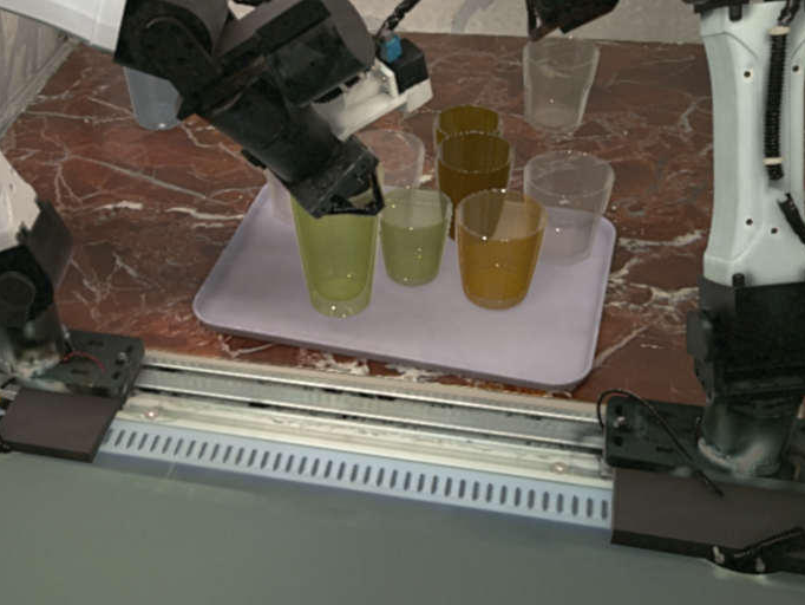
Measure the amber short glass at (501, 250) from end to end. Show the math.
Actual size ≈ 11.4 cm
Opposite edges: (501, 189), (501, 309)
Size in the image = 309 - 189 = 120 px
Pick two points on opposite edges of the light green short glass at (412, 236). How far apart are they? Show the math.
Actual size ≈ 9.9 cm
Opposite edges: (405, 285), (420, 186)
Size in the image = √((420 - 405)² + (285 - 186)²) = 100 px
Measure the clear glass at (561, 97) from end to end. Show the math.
Actual size ≈ 11.4 cm
Opposite edges: (561, 35), (561, 132)
Size in the image = 132 - 35 = 97 px
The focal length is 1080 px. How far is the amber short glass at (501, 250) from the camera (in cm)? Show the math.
Distance = focal length · actual size / size in the image = 1080 · 11.4 / 120 = 102.6 cm
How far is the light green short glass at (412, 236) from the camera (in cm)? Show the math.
Distance = focal length · actual size / size in the image = 1080 · 9.9 / 100 = 106.9 cm
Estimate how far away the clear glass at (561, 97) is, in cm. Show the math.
Distance = focal length · actual size / size in the image = 1080 · 11.4 / 97 = 126.9 cm
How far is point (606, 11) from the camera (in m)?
1.113
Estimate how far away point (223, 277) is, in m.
1.112
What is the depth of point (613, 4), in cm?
110.5
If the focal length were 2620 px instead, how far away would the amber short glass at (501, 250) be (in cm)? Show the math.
Distance = focal length · actual size / size in the image = 2620 · 11.4 / 120 = 248.9 cm
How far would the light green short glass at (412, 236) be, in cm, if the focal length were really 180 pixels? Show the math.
Distance = focal length · actual size / size in the image = 180 · 9.9 / 100 = 17.8 cm
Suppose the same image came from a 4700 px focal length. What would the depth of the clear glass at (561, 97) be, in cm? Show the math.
Distance = focal length · actual size / size in the image = 4700 · 11.4 / 97 = 552.4 cm
